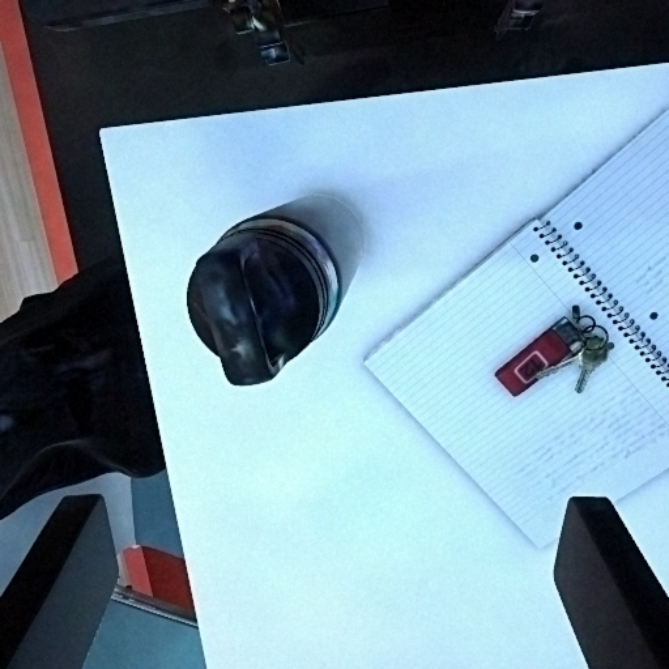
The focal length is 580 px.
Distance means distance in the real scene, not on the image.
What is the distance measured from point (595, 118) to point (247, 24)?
293 mm

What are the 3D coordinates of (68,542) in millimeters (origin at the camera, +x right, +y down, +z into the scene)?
(-43, 34, 94)

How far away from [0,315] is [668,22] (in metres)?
1.577

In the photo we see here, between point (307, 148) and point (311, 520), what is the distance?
0.385m

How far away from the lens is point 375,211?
525 mm

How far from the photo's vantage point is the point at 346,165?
0.516 m

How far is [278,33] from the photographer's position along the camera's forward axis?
1.454 ft

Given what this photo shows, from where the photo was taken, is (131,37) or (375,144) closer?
(375,144)

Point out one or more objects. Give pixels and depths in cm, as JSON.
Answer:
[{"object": "keys", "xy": [552, 345], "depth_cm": 52.2}, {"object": "water bottle", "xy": [306, 221], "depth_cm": 35.4}]

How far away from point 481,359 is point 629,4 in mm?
918

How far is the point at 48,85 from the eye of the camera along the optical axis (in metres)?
1.250

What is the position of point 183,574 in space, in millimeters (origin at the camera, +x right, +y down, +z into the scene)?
(-418, 665, 1612)

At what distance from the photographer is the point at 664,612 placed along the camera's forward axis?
3.28 inches

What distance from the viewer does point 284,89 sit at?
1.192m

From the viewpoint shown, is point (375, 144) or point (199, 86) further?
point (199, 86)

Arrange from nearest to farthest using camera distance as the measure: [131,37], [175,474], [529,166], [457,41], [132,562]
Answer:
1. [529,166]
2. [175,474]
3. [457,41]
4. [131,37]
5. [132,562]

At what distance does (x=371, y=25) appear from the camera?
1135 millimetres

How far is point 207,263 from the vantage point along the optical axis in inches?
10.68
